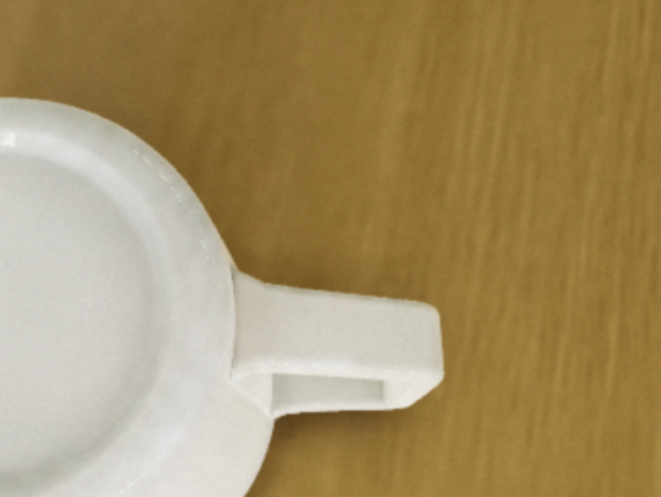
Judge whether the spot at pixel [167, 308] lies more than 0.05 meters away from the camera.
Answer:
yep
Which is farther from the spot the photo was taken from, the spot at pixel [276, 402] or the spot at pixel [39, 92]?
Answer:
the spot at pixel [39, 92]
the spot at pixel [486, 372] or the spot at pixel [22, 393] nearer to camera
Answer:
the spot at pixel [22, 393]
Is the spot at pixel [43, 356] in front of the spot at pixel [555, 453], as seen from the camera?
Answer:
yep
Q: distance between the spot at pixel [486, 372] and the spot at pixel [39, 92]? (Unit: m)
Answer:
0.150 meters
What's the length of the vector from the spot at pixel [555, 453] to the spot at pixel [22, 393]? (Unit: m)
Answer:
0.143 meters
